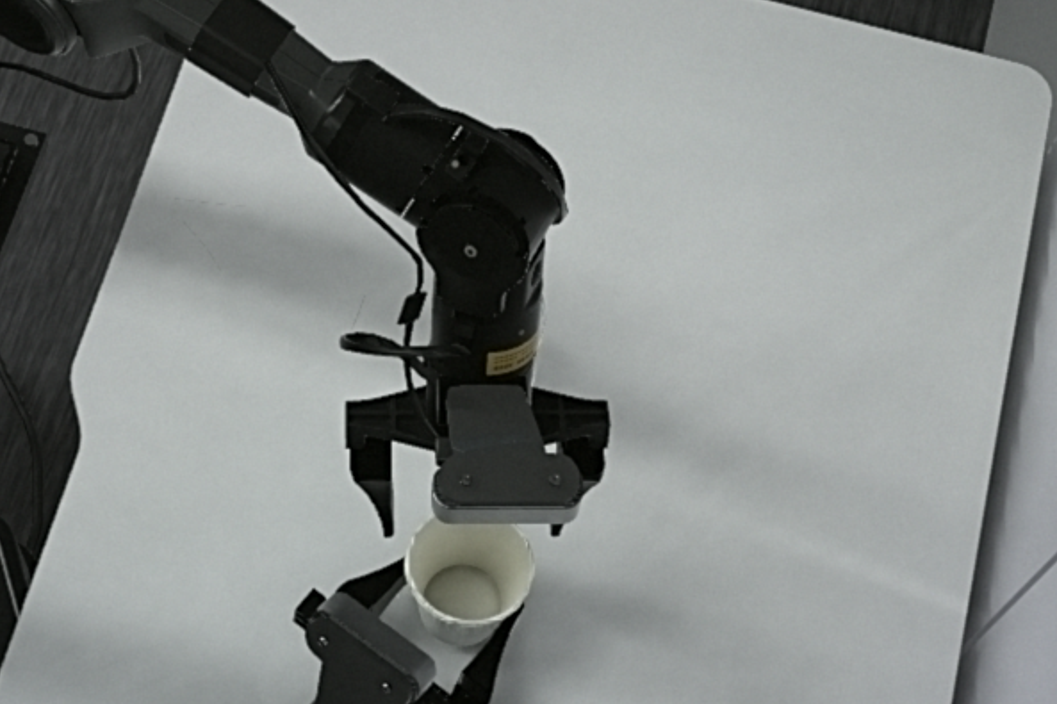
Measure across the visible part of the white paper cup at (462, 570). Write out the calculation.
Physical size ≈ 7.7 cm
Edges: (406, 563), (532, 580)
Apparent size = sqrt((532 - 406)^2 + (580 - 563)^2) = 127 px
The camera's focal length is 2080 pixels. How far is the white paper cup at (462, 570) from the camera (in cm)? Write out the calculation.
Depth = focal length * physical size / apparent size = 2080 * 7.7 / 127 = 126.1 cm
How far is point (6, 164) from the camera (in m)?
1.41
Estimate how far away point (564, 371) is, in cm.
140.7
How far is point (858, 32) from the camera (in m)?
1.53
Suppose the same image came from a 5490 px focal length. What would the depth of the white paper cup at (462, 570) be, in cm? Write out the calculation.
Depth = focal length * physical size / apparent size = 5490 * 7.7 / 127 = 332.9 cm
